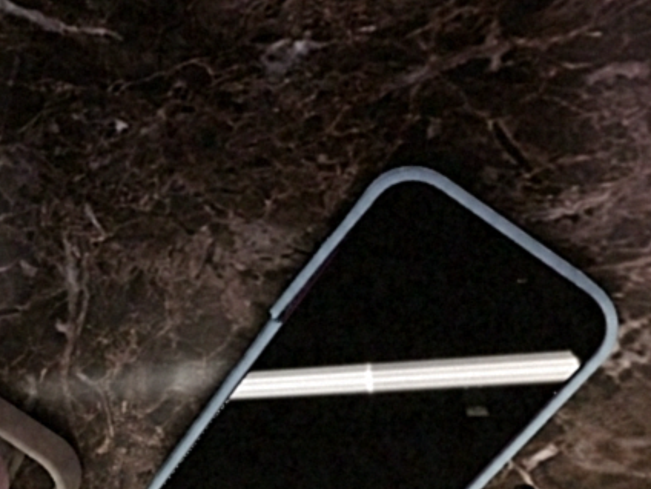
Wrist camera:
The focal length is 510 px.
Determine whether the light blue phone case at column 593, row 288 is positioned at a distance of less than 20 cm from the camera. yes
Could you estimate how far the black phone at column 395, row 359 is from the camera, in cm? 15.1 cm
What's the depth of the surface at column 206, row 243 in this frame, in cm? 15.9 cm
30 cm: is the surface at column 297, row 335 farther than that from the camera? no
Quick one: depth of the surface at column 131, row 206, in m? 0.158 m
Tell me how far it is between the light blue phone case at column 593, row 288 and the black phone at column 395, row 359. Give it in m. 0.055 m
